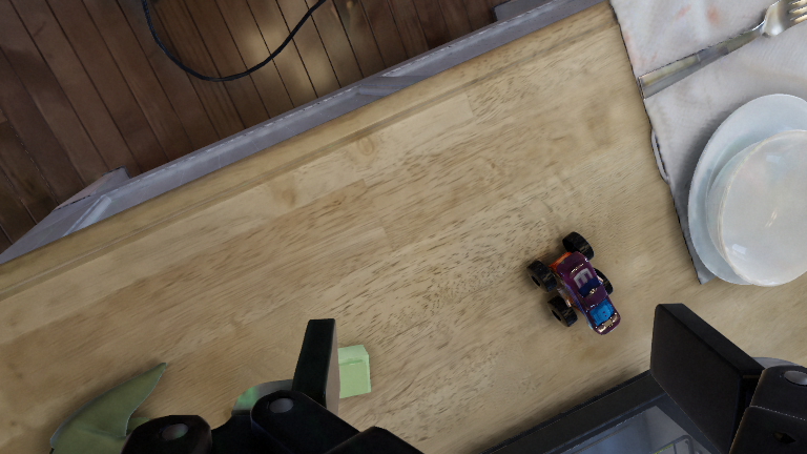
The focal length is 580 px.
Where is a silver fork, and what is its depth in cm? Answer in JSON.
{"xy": [698, 61], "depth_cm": 48.5}
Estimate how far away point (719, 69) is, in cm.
50.2
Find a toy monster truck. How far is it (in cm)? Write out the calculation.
Pixel: (575, 292)
Edge pixels: (558, 258), (604, 335)
Span in pixels = √((604 - 558)² + (335 - 258)²) = 90 px
Physical span ≈ 7.4 cm
Depth = focal length × physical span / span in pixels = 580 × 7.4 / 90 = 47.7 cm
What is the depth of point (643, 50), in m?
0.48
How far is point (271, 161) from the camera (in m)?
0.41
